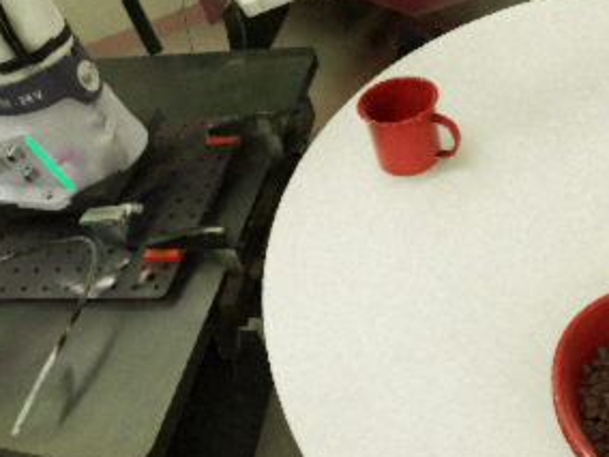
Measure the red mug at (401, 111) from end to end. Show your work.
Physical size ≈ 11.6 cm
Endpoints: (385, 79), (429, 169)
Size in pixels = sqrt((429 - 385)^2 + (169 - 79)^2) = 100 px
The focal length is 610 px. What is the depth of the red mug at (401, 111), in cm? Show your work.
Distance from the camera = focal length * physical size / size in pixels = 610 * 11.6 / 100 = 70.8 cm
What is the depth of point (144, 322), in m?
0.621
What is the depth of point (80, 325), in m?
0.629
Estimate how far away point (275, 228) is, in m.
0.676
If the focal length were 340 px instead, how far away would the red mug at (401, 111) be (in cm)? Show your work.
Distance from the camera = focal length * physical size / size in pixels = 340 * 11.6 / 100 = 39.4 cm
